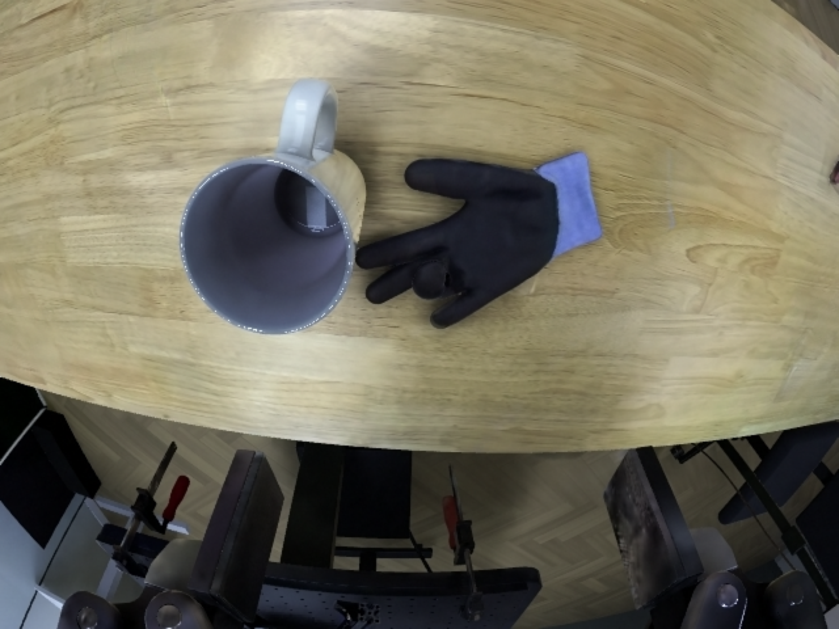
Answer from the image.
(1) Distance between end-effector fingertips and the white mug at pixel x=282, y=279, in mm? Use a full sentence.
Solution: The Euclidean distance from the gripper fingertips to the white mug is 159 millimetres.
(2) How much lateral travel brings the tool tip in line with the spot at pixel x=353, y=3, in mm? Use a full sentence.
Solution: The left/right displacement of the spot at pixel x=353, y=3 relative to the tool tip is 51 millimetres left.
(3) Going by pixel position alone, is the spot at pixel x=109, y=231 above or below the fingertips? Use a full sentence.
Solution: The spot at pixel x=109, y=231 appears above the fingertips in the frame.
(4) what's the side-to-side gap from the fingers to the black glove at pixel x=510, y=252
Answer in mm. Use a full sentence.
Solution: Seen from the wrist camera, the black glove is offset from the fingertips by 60 millimetres right.
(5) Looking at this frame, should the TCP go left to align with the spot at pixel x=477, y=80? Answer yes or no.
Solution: no
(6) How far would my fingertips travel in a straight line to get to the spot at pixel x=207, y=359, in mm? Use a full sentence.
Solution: The gap between the jaw tips and the spot at pixel x=207, y=359 is about 323 millimetres.
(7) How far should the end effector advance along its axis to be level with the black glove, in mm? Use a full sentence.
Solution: Looking down the gripper's axis, the fingertips are behind the black glove by 199 millimetres.
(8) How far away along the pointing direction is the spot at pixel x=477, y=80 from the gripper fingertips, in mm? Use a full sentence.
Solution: The axial distance from the jaws to the spot at pixel x=477, y=80 is 220 millimetres.
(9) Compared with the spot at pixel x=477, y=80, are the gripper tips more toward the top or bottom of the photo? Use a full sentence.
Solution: The gripper tips are nearer the bottom of the photo than the spot at pixel x=477, y=80.
